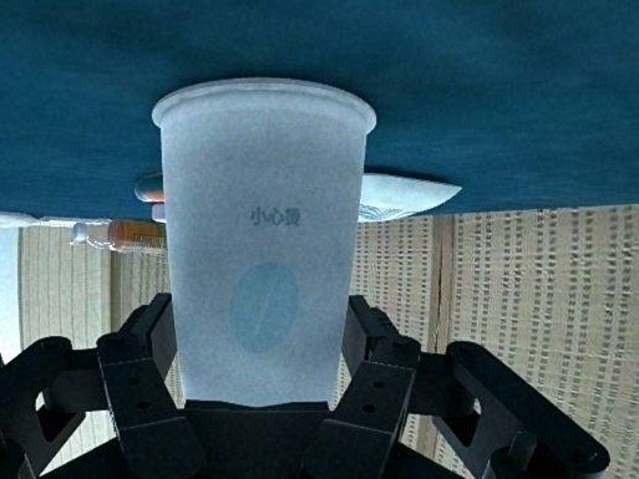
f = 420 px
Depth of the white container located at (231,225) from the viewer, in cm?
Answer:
10.8 cm
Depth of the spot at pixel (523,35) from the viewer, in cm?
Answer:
7.6 cm
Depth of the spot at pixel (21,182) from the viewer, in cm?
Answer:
27.0 cm
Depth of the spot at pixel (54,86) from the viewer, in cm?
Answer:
9.9 cm
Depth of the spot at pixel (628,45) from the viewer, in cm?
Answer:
7.1 cm
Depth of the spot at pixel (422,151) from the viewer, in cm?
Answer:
18.8 cm
